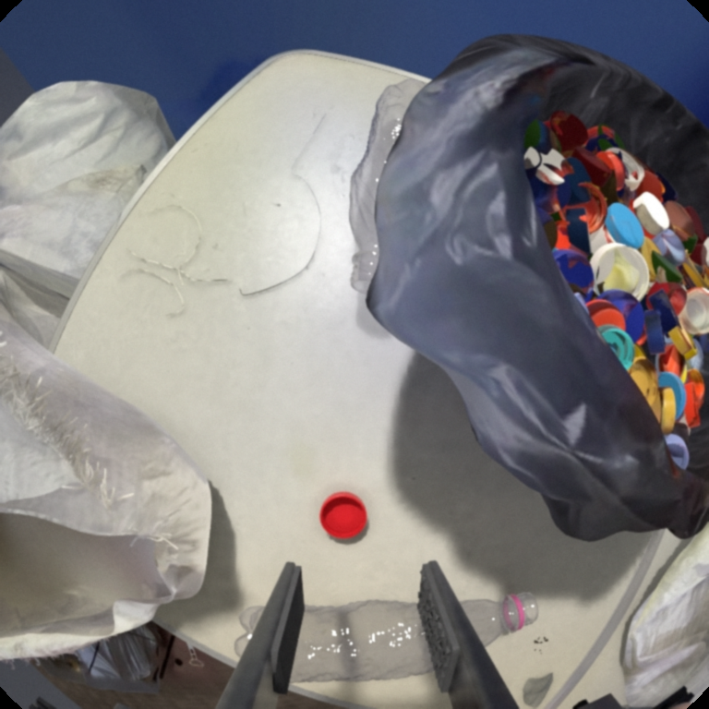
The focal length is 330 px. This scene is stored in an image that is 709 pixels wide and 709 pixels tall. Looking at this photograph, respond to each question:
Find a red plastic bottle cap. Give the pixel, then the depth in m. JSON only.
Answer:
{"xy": [342, 518], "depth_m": 0.205}

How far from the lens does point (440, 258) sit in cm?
10.1

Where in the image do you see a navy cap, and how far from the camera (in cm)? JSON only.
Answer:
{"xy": [654, 343], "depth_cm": 13.4}

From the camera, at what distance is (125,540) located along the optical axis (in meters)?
0.190

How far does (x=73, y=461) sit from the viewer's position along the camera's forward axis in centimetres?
9.6

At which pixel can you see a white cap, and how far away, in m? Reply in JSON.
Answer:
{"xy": [652, 216], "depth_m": 0.136}

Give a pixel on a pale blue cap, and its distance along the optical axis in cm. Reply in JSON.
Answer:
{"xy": [668, 244], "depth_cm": 13.7}

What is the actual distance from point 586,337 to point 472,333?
42 millimetres

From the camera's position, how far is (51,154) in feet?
0.828

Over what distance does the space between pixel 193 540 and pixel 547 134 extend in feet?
1.027

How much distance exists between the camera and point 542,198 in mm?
145

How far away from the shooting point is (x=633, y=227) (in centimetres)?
13.7

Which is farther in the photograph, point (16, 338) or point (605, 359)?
point (16, 338)

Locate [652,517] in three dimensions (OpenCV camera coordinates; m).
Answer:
(0.125, 0.068, 0.089)

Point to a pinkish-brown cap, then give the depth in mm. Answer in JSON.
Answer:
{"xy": [680, 225], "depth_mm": 136}

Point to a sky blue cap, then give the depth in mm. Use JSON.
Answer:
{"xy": [625, 219], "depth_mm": 137}

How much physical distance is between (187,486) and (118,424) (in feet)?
0.163

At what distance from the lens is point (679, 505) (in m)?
0.086

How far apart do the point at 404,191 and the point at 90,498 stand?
17.0 cm

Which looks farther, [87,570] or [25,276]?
[25,276]

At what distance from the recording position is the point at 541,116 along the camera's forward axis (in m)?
0.151

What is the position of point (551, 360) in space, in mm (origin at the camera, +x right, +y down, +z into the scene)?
(62, 2, 92)

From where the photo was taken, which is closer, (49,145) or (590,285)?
(590,285)
